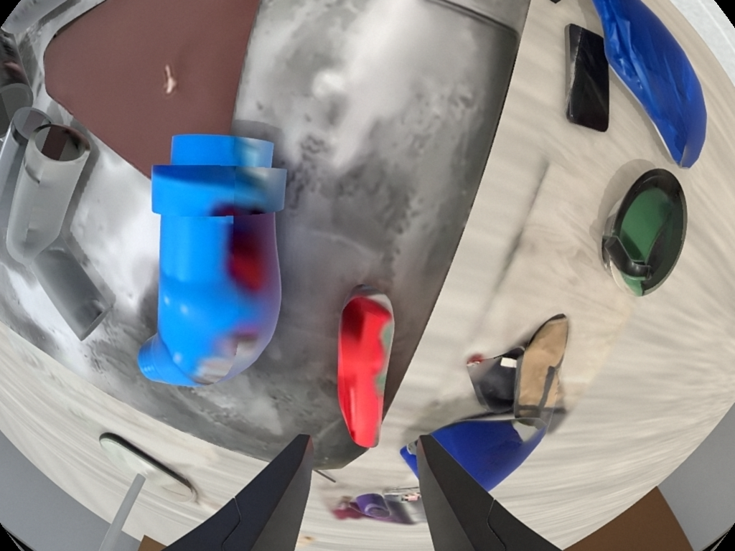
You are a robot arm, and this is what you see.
Question: Could you work out the distance between the blue plastic bag at (642, 74) and the blue pipe elbow at (224, 227)?
A. 160 mm B. 465 mm C. 228 mm D. 326 mm
Answer: B.

Question: distance from camera to the spot at (196, 331)?
A. 70 mm B. 132 mm
Answer: A.

Question: When you look at this photo, can you tell me which of the two, the black smartphone at (587, 77) or the blue pipe elbow at (224, 227), is positioned farther away from the camera that took it?
A. the black smartphone B. the blue pipe elbow
Answer: A.

Question: Are the camera and the blue plastic bag at (642, 74) separated by more than 100 mm?
A. No B. Yes
Answer: B.

